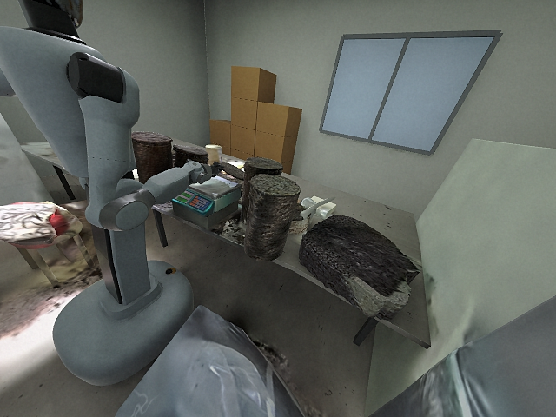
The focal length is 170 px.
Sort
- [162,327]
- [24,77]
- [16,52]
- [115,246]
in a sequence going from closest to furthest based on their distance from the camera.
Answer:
[16,52] < [24,77] < [115,246] < [162,327]

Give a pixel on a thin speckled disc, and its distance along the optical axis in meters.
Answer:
(239, 173), 1.148 meters

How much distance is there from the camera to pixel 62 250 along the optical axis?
1.326m

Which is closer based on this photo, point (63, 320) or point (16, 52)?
point (16, 52)

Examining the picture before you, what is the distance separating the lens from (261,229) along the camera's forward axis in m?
0.731

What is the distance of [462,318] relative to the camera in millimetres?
543

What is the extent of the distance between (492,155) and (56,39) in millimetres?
1600

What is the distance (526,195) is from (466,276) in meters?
0.303

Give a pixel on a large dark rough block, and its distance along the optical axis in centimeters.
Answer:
(363, 246), 87.2 centimeters

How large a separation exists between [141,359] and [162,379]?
207 mm

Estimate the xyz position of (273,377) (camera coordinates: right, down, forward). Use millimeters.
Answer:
(-23, 805, 829)

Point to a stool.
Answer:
(70,224)

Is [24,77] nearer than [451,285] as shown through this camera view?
Yes

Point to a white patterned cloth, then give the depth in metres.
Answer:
[18, 218], 1.003 metres

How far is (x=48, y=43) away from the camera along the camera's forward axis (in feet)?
1.366

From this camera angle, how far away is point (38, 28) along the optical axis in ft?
1.440

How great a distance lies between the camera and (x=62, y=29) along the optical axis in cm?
46.6

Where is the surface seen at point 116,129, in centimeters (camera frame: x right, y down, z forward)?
(-42.5, -21.0, 45.9)

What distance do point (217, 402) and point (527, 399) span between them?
2.798 feet

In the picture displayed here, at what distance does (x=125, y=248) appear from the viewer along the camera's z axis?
75.3 cm

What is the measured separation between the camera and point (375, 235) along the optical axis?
0.968 metres
